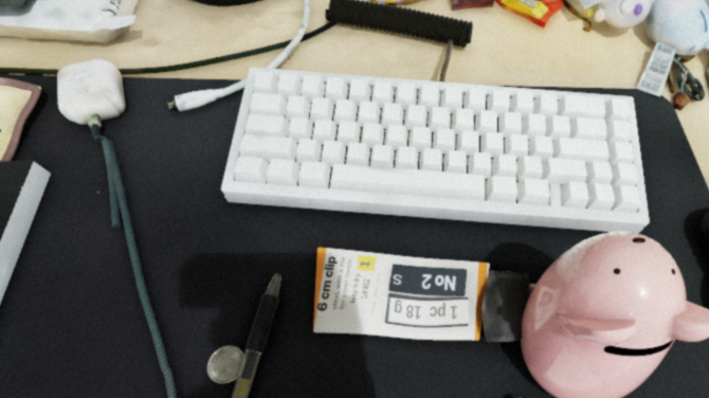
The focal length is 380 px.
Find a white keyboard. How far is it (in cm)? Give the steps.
Position in the image: (370, 143)
Endpoints: (233, 134), (642, 165)
Size in the image = sqrt((642 - 233)**2 + (165 - 134)**2) = 410 px
True size ~ 31.4 cm
Depth = focal length * true size / size in the image = 380 * 31.4 / 410 = 29.1 cm
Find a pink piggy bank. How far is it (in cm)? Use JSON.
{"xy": [607, 326], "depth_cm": 17.1}
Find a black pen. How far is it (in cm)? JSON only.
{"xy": [266, 310], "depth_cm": 25.3}
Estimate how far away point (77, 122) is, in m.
0.318
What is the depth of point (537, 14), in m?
0.406
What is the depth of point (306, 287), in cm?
27.2
